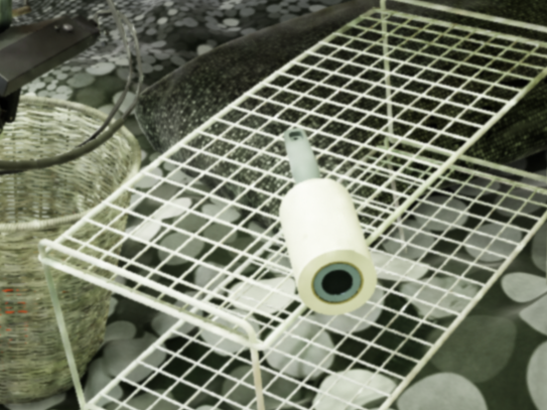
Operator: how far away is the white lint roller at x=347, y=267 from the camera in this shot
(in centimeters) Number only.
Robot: 91
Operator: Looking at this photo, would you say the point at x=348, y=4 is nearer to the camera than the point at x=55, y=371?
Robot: no
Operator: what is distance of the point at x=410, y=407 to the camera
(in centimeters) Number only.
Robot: 132
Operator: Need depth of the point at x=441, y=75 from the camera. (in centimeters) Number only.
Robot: 167
